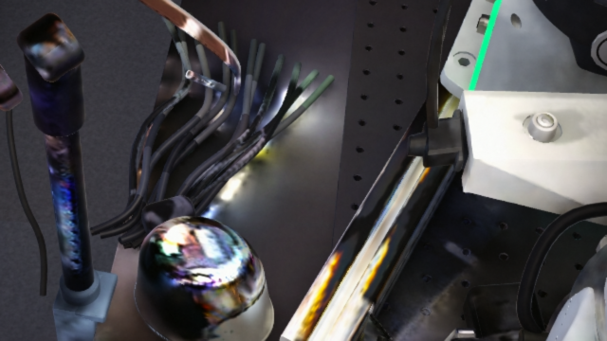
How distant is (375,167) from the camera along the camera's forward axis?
806 millimetres

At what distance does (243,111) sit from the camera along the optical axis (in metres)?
0.830

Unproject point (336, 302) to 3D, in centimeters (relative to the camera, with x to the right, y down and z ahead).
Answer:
(2.0, 8.1, 70.3)

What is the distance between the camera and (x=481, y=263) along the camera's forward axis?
76.3 cm

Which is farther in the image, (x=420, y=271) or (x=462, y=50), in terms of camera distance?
(x=462, y=50)

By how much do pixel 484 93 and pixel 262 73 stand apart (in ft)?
1.391

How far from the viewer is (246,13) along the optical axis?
0.907 meters

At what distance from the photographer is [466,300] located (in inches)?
28.43

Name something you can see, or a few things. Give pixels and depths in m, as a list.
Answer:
- shiny cup (176, 286): 0.682 m

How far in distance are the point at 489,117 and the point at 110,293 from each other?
1.159 feet

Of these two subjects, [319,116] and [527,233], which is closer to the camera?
[527,233]

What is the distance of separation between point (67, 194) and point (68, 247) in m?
0.053

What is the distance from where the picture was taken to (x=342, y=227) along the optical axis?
77.1 cm

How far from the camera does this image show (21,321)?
1665 millimetres

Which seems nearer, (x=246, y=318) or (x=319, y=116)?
(x=246, y=318)

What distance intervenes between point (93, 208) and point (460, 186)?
3.572ft

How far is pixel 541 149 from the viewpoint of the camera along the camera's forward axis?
44.2 cm

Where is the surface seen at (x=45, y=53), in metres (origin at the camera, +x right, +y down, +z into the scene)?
(-0.121, -0.055, 0.542)
